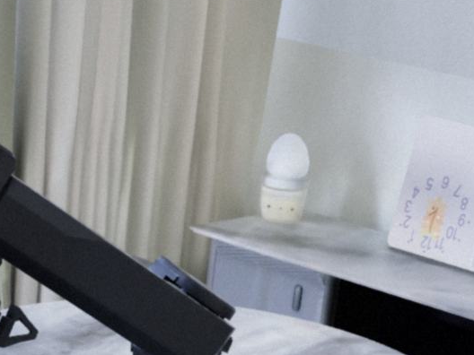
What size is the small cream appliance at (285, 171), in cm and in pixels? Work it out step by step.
Physical span ≈ 20.3 cm
Opposite edges: (281, 223), (289, 133)
Apparent span = √((289 - 281)² + (223 - 133)²) = 90 px
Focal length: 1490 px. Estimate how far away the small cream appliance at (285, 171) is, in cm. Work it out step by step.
Distance = focal length × physical span / apparent span = 1490 × 20.3 / 90 = 336.1 cm
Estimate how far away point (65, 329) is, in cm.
258.0
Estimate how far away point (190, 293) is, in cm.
179.8
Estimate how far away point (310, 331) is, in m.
2.768
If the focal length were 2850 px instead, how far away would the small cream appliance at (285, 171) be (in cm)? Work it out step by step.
Distance = focal length × physical span / apparent span = 2850 × 20.3 / 90 = 642.8 cm
